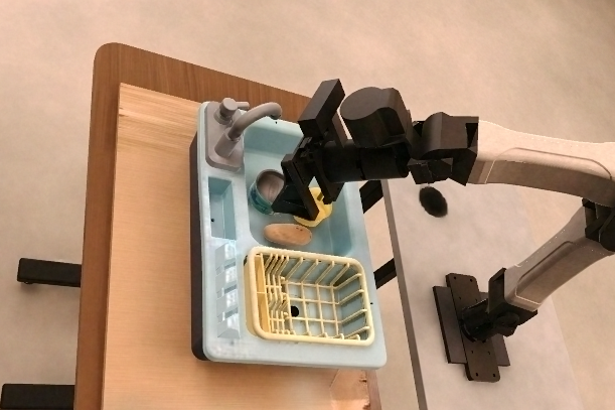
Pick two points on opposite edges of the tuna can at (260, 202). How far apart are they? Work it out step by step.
Actual span ≈ 5.3 cm
Edge pixels: (249, 187), (270, 215)
Apparent span = √((270 - 249)² + (215 - 187)²) = 35 px
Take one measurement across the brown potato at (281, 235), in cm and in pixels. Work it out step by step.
Actual span ≈ 7.4 cm
Edge pixels: (263, 235), (311, 235)
Apparent span = 311 - 263 = 48 px
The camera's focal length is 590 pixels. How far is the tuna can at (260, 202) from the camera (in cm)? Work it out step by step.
Distance = focal length · actual span / apparent span = 590 · 5.3 / 35 = 89.3 cm
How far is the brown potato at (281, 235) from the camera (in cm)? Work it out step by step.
Distance = focal length · actual span / apparent span = 590 · 7.4 / 48 = 91.0 cm
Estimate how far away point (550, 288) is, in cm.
89.1
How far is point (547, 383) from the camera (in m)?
1.106
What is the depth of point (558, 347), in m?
1.168
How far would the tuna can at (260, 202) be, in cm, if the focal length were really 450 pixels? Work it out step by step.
Distance = focal length · actual span / apparent span = 450 · 5.3 / 35 = 68.1 cm
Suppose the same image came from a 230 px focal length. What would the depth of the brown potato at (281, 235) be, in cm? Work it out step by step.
Distance = focal length · actual span / apparent span = 230 · 7.4 / 48 = 35.5 cm
